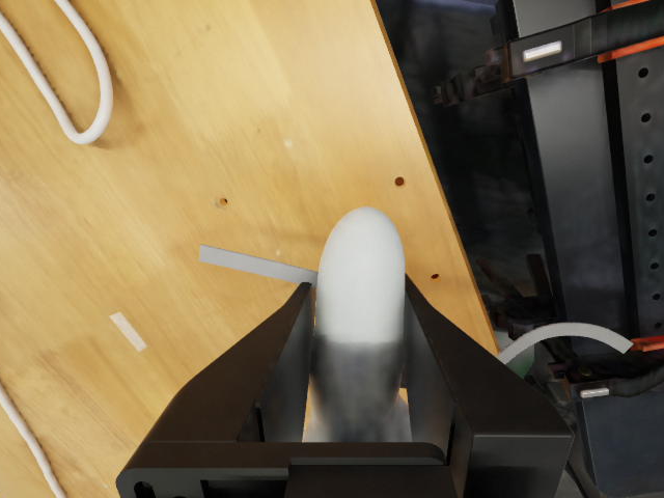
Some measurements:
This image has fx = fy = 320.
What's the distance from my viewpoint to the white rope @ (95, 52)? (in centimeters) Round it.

Its depth is about 21 centimeters.

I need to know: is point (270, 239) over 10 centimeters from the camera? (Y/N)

Y

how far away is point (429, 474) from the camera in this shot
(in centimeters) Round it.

5 centimeters or so.

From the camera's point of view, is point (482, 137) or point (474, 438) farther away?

Point (482, 137) is the more distant one.

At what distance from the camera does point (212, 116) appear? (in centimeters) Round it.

That's 22 centimeters.

